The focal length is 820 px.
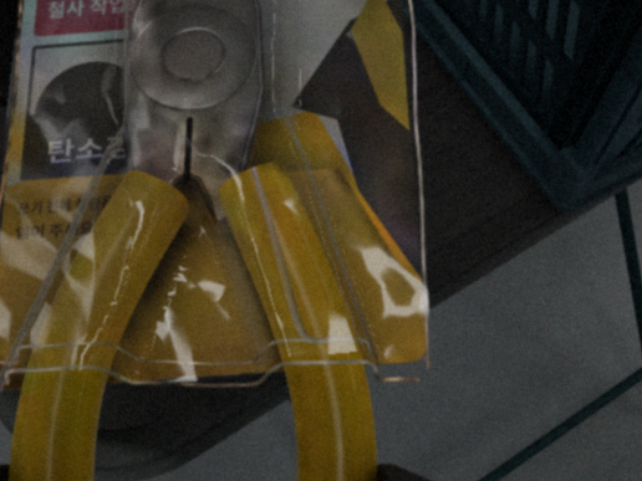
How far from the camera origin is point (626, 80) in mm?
238

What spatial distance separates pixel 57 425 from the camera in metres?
0.111

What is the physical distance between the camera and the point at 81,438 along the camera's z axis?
0.113 metres

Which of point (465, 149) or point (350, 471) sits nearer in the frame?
point (350, 471)

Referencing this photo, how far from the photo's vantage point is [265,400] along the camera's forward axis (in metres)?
0.261

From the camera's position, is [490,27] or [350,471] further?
[490,27]

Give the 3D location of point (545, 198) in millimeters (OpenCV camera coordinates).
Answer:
(80, -15, 298)

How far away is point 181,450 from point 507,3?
181 millimetres

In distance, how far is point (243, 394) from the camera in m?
0.257

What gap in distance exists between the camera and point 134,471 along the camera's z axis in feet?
0.820

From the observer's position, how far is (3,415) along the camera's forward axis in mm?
249

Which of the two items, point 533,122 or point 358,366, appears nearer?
point 358,366

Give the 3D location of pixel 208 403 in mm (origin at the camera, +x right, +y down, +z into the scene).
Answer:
(-35, 51, 255)

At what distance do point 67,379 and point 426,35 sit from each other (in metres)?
0.246

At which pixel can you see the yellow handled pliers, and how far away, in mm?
[182,60], 128 mm

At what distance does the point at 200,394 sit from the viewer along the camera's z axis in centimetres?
25.6

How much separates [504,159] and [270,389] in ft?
0.401

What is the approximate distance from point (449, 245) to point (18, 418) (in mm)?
196
